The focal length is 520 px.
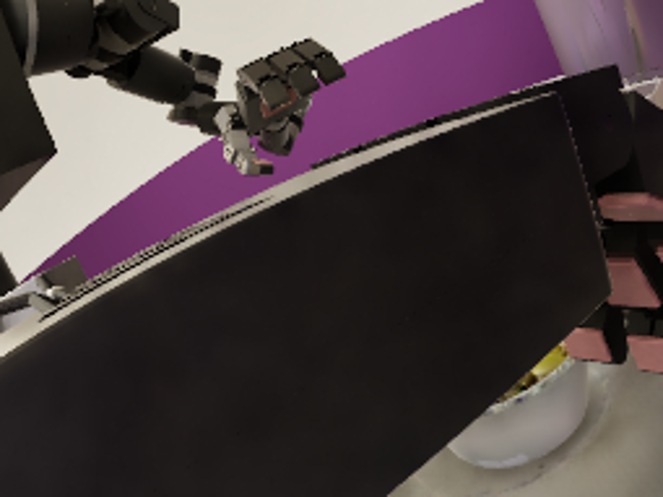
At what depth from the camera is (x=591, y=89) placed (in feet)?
0.297

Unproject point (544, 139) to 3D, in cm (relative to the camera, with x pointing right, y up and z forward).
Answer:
(3.2, 1.7, 7.3)

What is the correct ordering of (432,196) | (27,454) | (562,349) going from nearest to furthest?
(27,454), (432,196), (562,349)

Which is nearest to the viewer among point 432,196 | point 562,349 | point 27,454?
point 27,454

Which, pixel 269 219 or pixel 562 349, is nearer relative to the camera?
pixel 269 219

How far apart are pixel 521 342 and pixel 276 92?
55.6 centimetres

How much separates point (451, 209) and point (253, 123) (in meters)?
0.772

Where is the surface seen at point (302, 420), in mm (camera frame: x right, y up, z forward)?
(-4, -18, 54)

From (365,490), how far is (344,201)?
0.111ft

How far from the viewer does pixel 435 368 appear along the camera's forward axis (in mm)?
63

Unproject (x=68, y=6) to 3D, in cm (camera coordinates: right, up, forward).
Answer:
(-39.3, 34.5, 63.5)

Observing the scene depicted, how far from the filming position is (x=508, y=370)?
6.9cm

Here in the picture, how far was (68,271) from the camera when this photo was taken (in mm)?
151

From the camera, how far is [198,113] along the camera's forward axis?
108.9 centimetres

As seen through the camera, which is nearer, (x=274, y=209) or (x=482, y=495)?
(x=274, y=209)

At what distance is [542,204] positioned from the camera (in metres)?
0.073

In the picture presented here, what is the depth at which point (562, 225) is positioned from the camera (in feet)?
0.246

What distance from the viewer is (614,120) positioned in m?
0.094

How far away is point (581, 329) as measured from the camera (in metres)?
0.211

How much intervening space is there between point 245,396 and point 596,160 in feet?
0.259

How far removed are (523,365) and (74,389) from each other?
0.059 meters
